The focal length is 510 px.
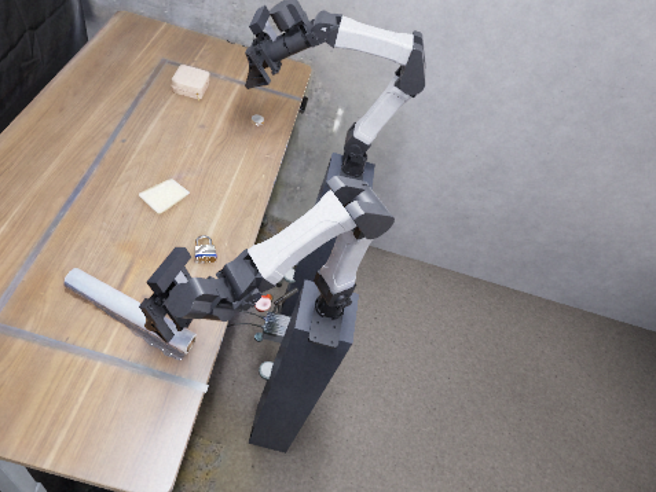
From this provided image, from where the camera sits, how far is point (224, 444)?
6.024 feet

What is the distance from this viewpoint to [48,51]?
5.220 feet

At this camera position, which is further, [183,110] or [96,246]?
[183,110]

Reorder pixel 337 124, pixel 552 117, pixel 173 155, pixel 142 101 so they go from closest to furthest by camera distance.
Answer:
pixel 173 155
pixel 142 101
pixel 552 117
pixel 337 124

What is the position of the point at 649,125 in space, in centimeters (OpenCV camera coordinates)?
(112.7, -42.5, 183.0)

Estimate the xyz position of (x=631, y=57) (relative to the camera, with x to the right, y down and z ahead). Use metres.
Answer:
(0.973, -0.609, 1.659)

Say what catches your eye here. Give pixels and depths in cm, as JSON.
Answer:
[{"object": "pink jewelry box", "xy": [189, 76], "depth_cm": 158.1}, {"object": "yellow sponge", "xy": [171, 190], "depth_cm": 132.8}]

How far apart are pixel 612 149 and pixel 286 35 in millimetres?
1354

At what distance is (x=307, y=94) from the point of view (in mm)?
1956

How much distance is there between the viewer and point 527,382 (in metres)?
2.31

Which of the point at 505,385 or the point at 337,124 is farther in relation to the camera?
the point at 505,385

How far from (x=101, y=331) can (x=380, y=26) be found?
1304 mm

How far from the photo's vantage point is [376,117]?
4.485ft

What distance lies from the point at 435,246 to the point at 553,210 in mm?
543

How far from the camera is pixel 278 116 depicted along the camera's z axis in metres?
1.64

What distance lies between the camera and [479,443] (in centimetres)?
208.4

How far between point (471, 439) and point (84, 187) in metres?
1.70

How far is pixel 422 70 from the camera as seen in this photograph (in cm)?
122.2
